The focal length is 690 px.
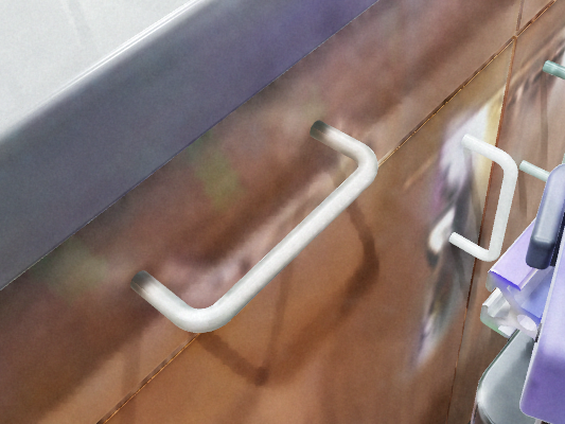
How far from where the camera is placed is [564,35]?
1.503 ft

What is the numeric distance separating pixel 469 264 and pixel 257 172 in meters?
0.336

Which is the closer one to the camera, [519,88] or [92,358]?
[92,358]

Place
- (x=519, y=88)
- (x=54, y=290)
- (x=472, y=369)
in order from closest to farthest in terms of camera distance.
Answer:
(x=54, y=290), (x=519, y=88), (x=472, y=369)

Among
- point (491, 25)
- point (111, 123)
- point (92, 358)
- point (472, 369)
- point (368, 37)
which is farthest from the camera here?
point (472, 369)

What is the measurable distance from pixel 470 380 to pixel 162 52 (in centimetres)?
71.2

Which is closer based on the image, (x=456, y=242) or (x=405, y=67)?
(x=405, y=67)

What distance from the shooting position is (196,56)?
181 millimetres

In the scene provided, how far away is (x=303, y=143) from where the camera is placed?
11.03 inches

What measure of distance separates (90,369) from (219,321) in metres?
0.057

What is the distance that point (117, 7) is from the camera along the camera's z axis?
0.574ft

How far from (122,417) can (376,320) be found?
21.5cm

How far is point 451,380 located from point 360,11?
0.567m

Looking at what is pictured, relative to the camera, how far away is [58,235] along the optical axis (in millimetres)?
175

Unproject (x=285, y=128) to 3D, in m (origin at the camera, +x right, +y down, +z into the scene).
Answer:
(0.001, -0.032, 0.265)

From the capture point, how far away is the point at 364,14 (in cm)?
26.7

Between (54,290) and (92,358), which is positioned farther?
(92,358)

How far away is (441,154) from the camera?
1.300 ft

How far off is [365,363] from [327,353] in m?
0.073

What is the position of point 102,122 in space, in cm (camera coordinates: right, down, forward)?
(-4.4, -2.2, 16.8)

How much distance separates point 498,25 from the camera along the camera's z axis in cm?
36.9

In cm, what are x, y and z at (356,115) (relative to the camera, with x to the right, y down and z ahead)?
(3.3, -4.3, 30.1)

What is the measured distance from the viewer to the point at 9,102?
0.155 metres
